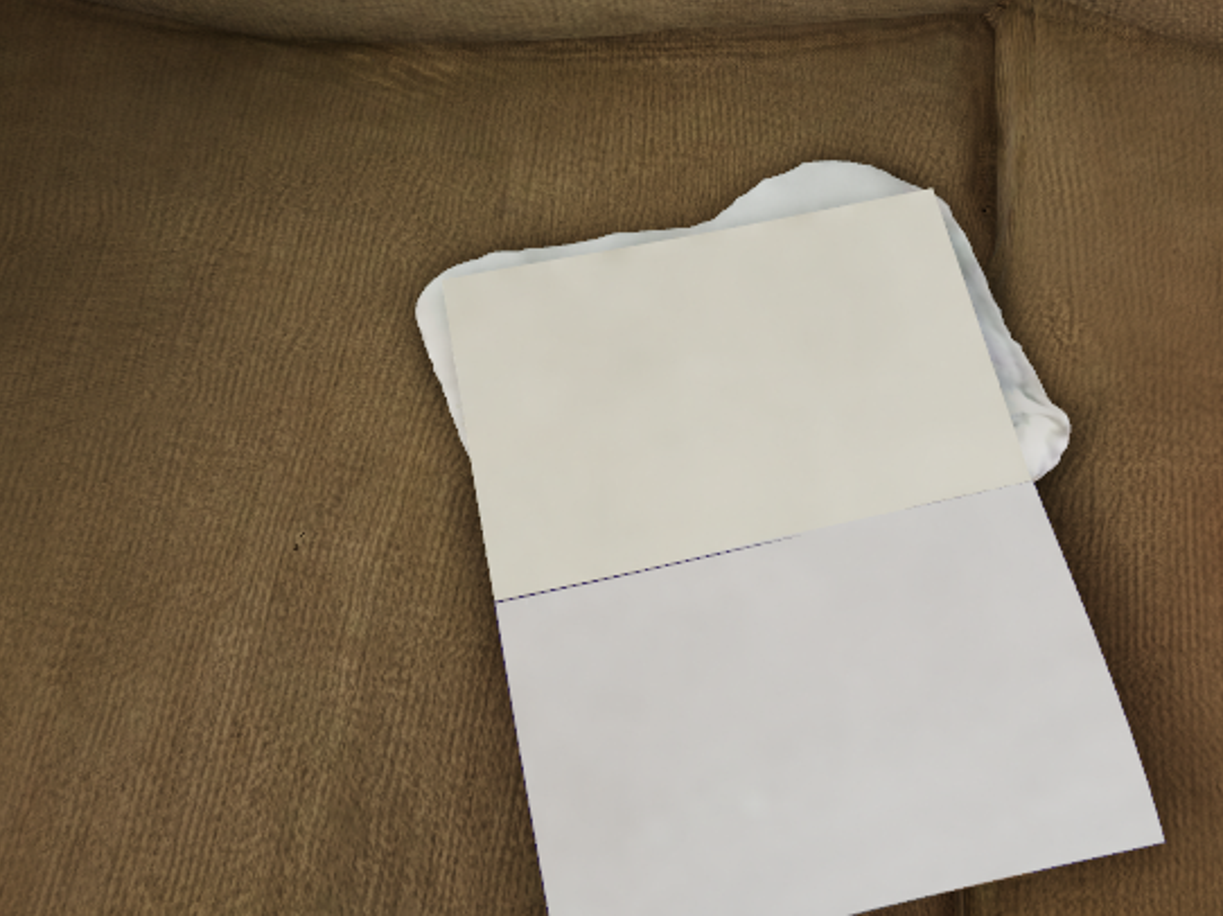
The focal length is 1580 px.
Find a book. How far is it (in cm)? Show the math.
Position in the image: (896, 630)
Edge pixels: (499, 625), (1048, 522)
Size in pixels = √((1048 - 499)² + (625 - 522)²) = 559 px
Real size ≈ 22.6 cm
Depth = focal length × real size / size in pixels = 1580 × 22.6 / 559 = 63.9 cm
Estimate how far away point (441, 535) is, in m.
0.661
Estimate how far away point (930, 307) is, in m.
0.696
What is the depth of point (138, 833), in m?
0.607
